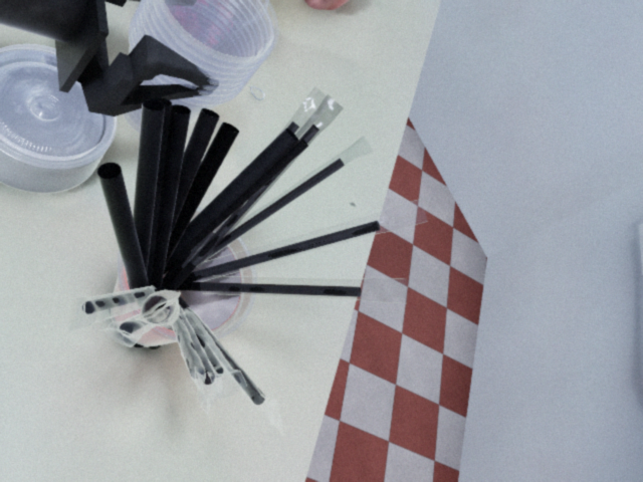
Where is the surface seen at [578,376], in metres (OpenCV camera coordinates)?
(0.570, 0.300, 1.410)

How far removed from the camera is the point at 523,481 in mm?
1376

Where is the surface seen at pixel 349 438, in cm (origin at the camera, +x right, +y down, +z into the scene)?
(6.2, 44.1, 141.9)

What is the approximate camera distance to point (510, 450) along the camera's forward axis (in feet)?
4.78

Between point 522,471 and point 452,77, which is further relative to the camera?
point 452,77

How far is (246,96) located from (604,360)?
1.09 meters

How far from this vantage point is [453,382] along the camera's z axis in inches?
65.72

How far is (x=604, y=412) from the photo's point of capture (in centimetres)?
130.1

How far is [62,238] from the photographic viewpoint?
46.5 cm

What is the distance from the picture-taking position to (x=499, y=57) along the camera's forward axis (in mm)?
1759

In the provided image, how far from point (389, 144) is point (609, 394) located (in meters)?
0.90

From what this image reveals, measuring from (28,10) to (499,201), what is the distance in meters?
1.66

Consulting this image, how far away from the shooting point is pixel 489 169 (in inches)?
73.82

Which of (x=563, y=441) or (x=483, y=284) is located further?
(x=483, y=284)

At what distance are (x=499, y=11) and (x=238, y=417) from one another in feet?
5.09

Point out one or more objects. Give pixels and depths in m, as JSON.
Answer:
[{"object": "black straw", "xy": [116, 212], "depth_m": 0.341}, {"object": "wrapped straw", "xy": [252, 391], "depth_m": 0.309}]

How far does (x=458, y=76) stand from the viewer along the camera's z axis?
1865 mm

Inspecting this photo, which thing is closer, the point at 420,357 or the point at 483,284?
the point at 420,357
